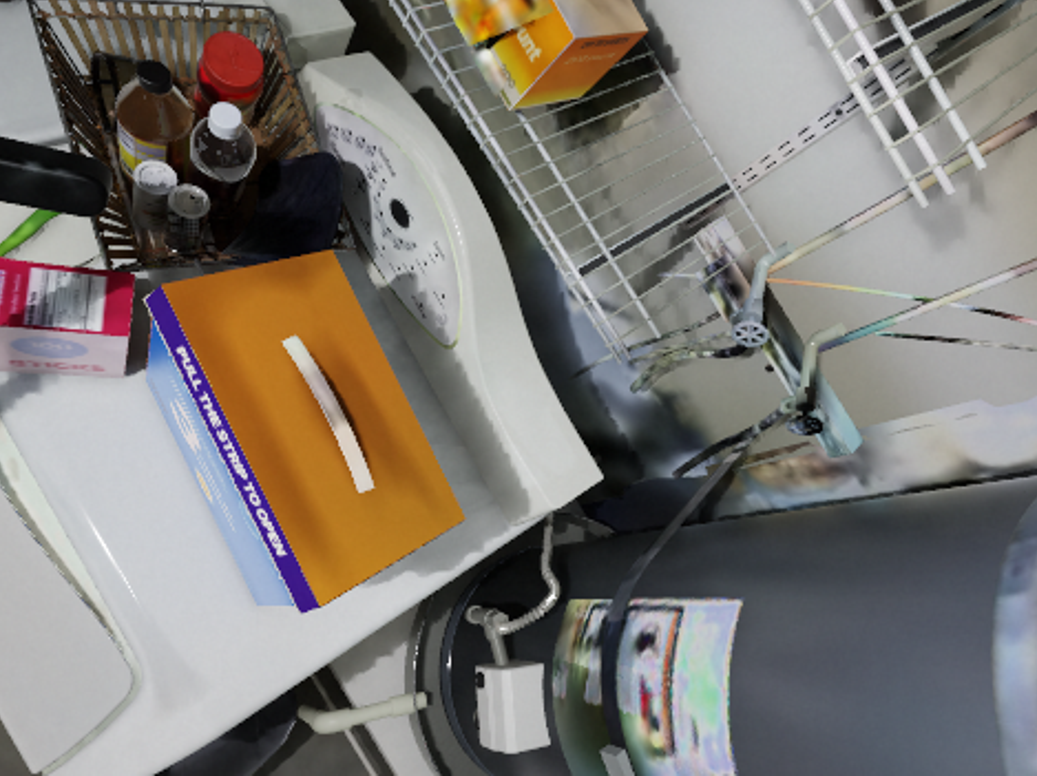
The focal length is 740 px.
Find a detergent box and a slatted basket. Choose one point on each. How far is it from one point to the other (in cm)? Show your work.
Detergent box: pixel (359, 478), depth ≈ 63.2 cm
Slatted basket: pixel (144, 250), depth ≈ 85.3 cm
Difference in the image plane ≈ 38.8 cm
Depth difference = 85.3 − 63.2 = 22.1 cm
Straight-line distance = √(difference in the image plane² + depth difference²) = √(38.8² + 22.1²) = 44.7 cm
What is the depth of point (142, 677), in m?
0.775
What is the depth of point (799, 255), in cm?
96.4
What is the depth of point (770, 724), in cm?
67.9
